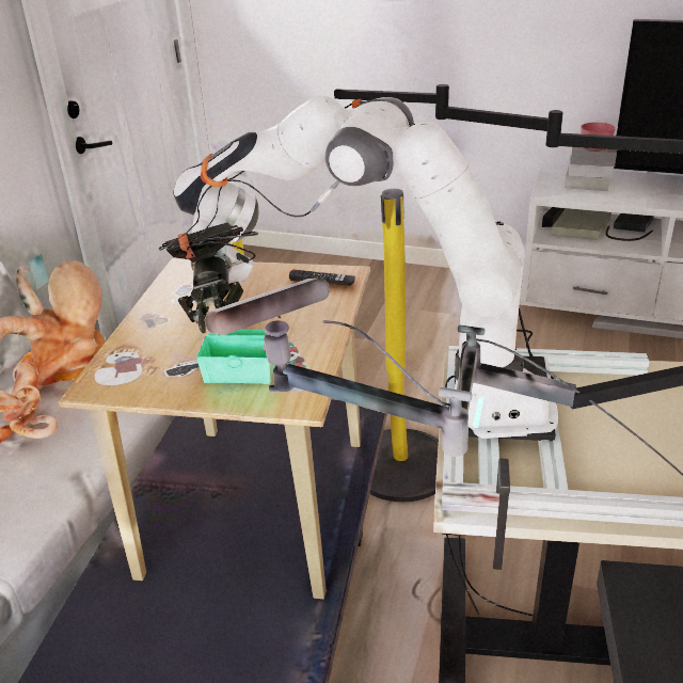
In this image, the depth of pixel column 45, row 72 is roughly two hundred seventy-five centimetres.
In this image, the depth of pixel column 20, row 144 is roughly two hundred seventy-one centimetres.
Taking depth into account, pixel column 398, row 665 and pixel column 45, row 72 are two hundred twenty-eight centimetres apart.
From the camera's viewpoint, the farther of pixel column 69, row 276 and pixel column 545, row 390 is pixel column 69, row 276.
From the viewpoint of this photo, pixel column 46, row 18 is two hundred seventy-two centimetres away.
